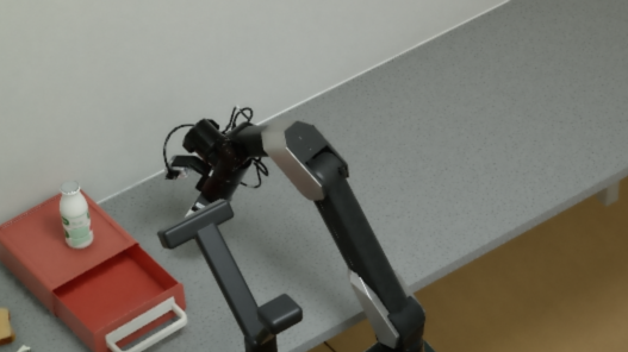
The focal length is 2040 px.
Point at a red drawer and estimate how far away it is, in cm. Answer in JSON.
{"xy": [78, 288], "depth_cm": 381.3}
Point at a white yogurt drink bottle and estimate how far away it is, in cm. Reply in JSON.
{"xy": [78, 232], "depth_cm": 375.8}
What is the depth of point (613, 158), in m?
4.04
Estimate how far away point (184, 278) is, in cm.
383.6
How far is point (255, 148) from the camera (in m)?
3.54
